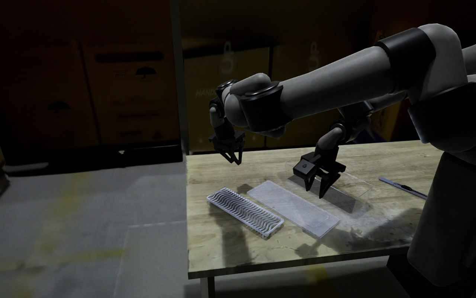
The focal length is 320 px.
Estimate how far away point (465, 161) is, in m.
0.540
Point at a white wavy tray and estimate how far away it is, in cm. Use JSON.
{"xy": [251, 225], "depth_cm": 89.3}
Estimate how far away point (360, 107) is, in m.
0.709
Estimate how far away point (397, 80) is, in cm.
47.5
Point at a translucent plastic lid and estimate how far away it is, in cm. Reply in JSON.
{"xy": [280, 201], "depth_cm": 101.1}
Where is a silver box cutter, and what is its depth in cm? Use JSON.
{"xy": [399, 185], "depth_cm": 109.9}
